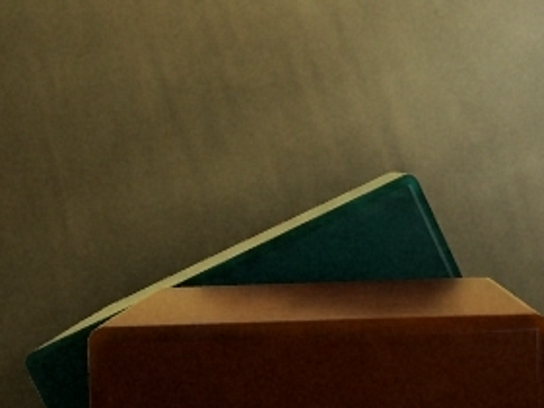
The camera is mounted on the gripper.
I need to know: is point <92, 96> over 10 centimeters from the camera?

Yes.

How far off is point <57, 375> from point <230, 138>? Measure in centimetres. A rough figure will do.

Around 6 centimeters.

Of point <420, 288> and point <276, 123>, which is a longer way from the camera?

Point <276, 123> is deeper.

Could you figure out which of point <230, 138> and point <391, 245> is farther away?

The farther one is point <230, 138>.

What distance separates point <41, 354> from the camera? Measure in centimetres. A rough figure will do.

Around 15 centimeters.

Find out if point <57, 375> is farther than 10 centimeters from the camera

Yes.

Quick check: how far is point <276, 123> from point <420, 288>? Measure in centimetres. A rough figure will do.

~7 centimeters

